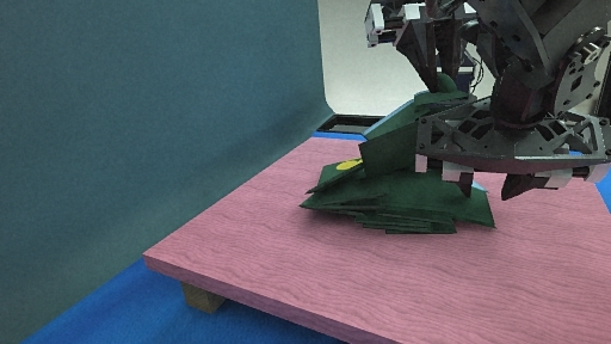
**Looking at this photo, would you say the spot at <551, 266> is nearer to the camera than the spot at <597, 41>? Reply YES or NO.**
NO

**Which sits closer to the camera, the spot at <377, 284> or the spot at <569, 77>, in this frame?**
the spot at <569, 77>

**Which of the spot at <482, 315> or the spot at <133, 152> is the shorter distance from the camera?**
the spot at <482, 315>

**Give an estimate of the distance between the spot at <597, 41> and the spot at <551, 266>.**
19.6 cm

